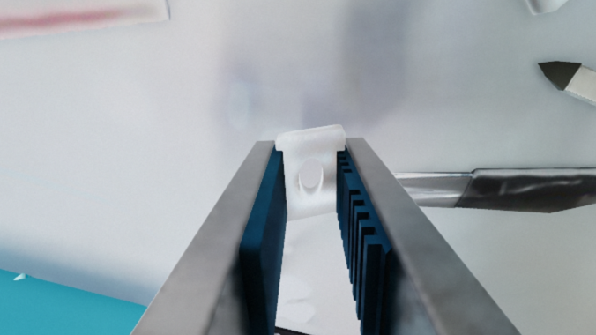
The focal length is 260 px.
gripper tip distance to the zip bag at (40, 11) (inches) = 6
